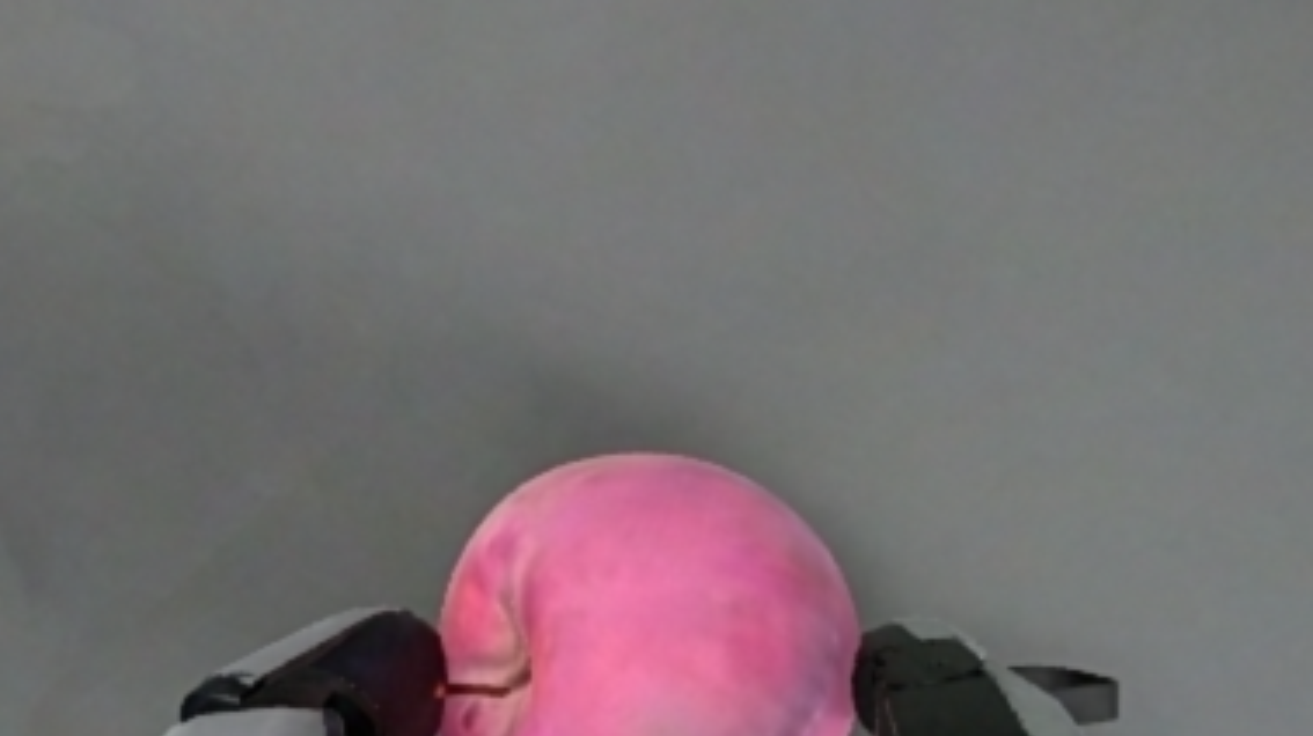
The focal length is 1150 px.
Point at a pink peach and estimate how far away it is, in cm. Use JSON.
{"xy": [606, 584], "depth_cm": 17.7}
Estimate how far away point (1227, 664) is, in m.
0.273
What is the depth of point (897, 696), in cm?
16.9
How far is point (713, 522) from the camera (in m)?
0.186
